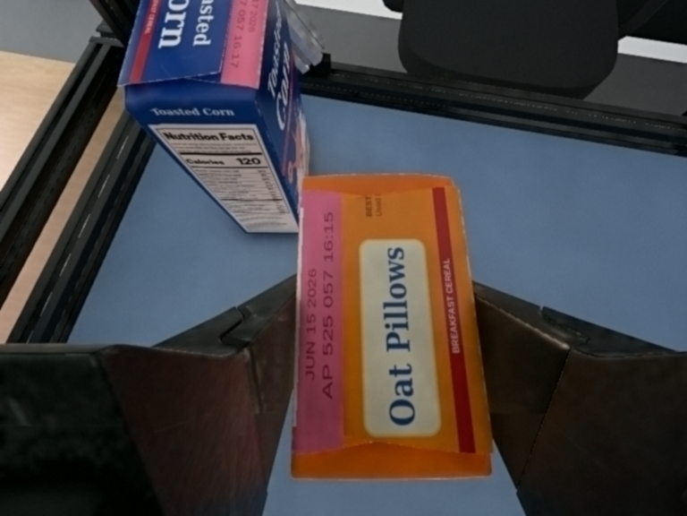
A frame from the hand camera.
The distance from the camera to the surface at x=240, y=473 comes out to 4.5 cm.
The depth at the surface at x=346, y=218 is 7.3 cm.
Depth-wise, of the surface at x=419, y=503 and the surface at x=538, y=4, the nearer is the surface at x=419, y=503.
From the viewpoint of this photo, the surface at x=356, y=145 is 22.0 cm away.
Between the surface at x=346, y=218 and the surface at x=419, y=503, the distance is 17.5 cm.
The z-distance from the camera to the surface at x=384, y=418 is 6.1 cm.
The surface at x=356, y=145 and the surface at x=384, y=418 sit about 20.1 cm from each other.
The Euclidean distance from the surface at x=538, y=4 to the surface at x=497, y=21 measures 11.3 cm.
